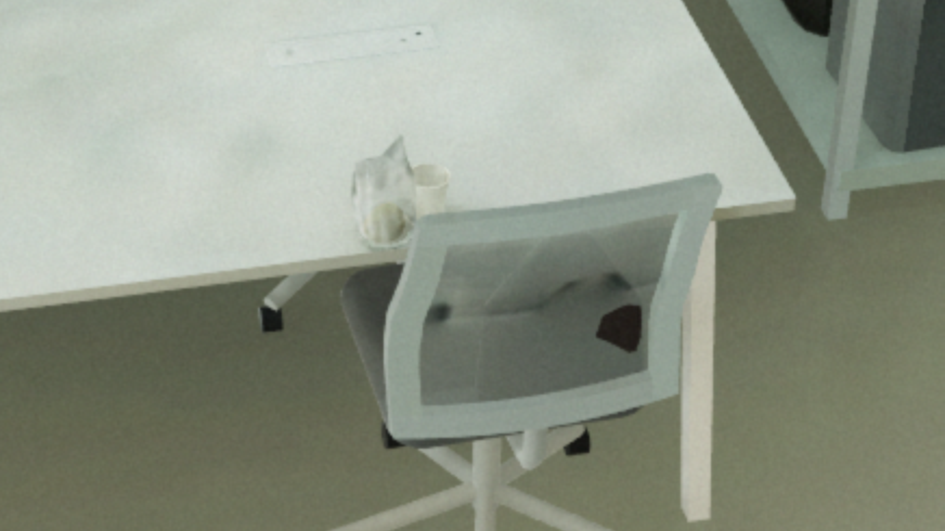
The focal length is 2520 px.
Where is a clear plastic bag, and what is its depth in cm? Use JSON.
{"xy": [395, 217], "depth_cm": 388.7}
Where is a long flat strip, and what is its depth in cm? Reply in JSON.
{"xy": [358, 42], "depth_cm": 437.0}
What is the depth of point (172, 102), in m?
4.243
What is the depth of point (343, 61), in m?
4.327
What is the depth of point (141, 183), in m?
4.066
